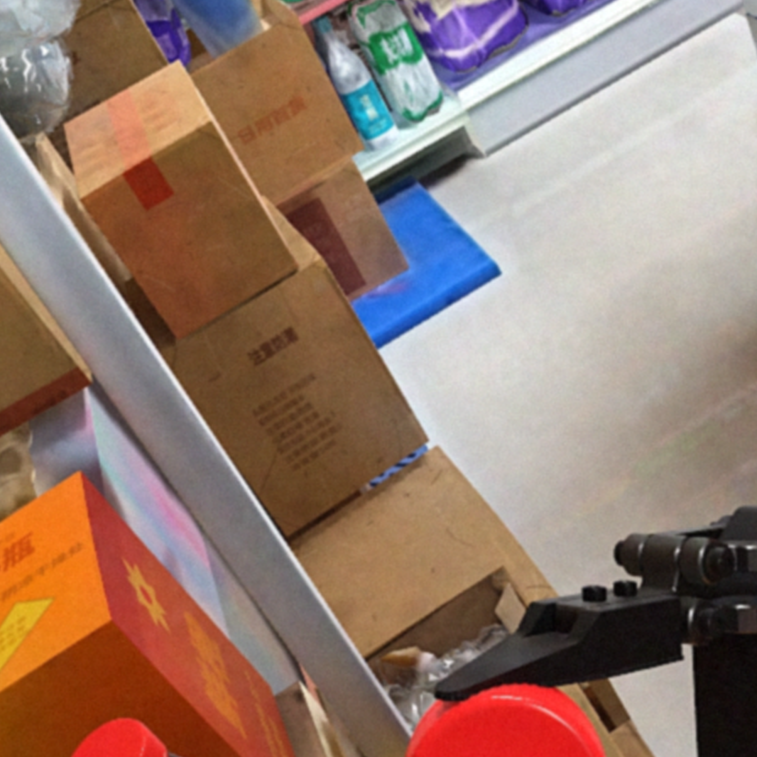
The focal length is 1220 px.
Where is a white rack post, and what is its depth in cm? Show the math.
Pixel: (183, 438)
Edges: (118, 410), (172, 374)
Span in pixels = √((172 − 118)² + (410 − 374)²) = 65 px
True span ≈ 4.3 cm
Depth = focal length × true span / span in pixels = 1220 × 4.3 / 65 = 80.7 cm
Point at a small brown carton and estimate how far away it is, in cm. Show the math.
Pixel: (161, 183)
Edges: (108, 240), (239, 161)
Span in pixels = √((239 − 108)² + (240 − 161)²) = 153 px
True span ≈ 18.7 cm
Depth = focal length × true span / span in pixels = 1220 × 18.7 / 153 = 149.1 cm
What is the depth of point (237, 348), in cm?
161.4
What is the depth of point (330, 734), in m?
1.304
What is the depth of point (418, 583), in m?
1.630
